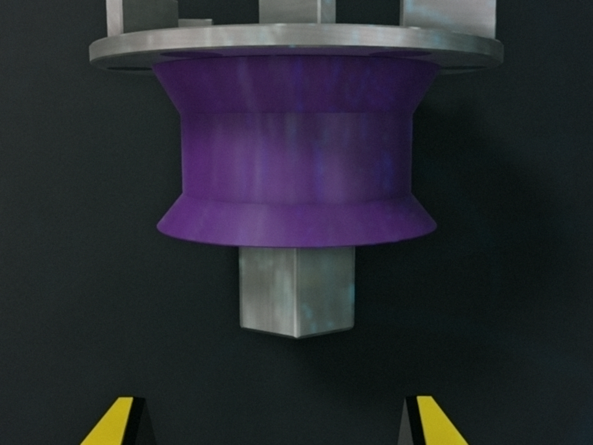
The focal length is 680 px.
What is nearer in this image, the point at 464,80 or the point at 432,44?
the point at 432,44

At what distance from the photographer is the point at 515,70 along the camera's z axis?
160 mm

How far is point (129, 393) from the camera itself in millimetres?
146

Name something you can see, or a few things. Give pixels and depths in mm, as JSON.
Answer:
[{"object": "pulley", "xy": [288, 168], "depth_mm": 105}]

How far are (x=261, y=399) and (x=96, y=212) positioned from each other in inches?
2.19

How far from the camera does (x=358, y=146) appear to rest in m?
0.107

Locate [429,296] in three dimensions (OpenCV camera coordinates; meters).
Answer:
(0.029, 0.016, 0.150)

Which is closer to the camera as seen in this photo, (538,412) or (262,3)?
(262,3)

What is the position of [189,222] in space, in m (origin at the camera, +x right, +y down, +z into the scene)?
(-0.018, 0.000, 0.111)

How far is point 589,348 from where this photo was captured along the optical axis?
0.147 m

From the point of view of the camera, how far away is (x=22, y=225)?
0.502 feet

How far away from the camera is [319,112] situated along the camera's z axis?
0.342ft

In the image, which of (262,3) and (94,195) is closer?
(262,3)

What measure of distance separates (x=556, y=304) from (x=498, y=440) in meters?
0.032

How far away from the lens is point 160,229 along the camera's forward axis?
0.118 meters

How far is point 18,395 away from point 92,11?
9.0cm

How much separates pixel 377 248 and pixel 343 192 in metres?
0.047

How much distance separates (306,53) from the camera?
0.096 metres
